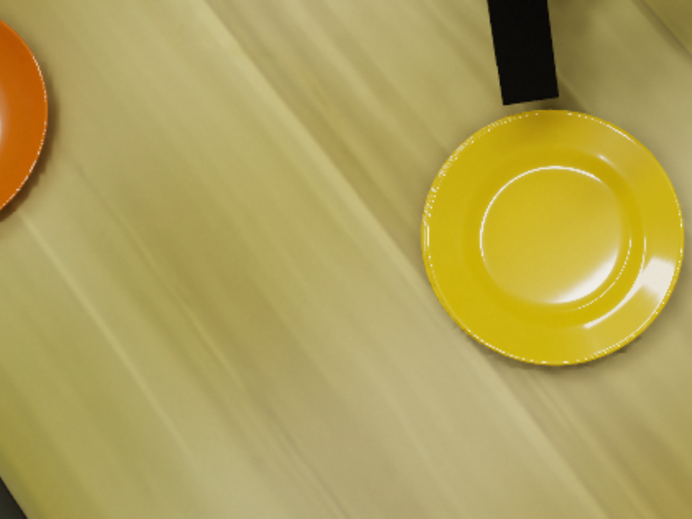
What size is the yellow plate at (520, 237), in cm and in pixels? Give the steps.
True size ≈ 14.5 cm
Edge pixels: (424, 238), (683, 238)
Apparent size = 683 - 424 = 259 px
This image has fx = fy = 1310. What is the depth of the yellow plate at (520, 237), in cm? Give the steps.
Distance = focal length * true size / apparent size = 1310 * 14.5 / 259 = 73.3 cm
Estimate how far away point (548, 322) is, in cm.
73.1
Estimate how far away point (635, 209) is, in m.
0.739
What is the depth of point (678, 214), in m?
0.730
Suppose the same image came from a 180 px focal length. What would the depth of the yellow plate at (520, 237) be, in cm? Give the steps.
Distance = focal length * true size / apparent size = 180 * 14.5 / 259 = 10.1 cm
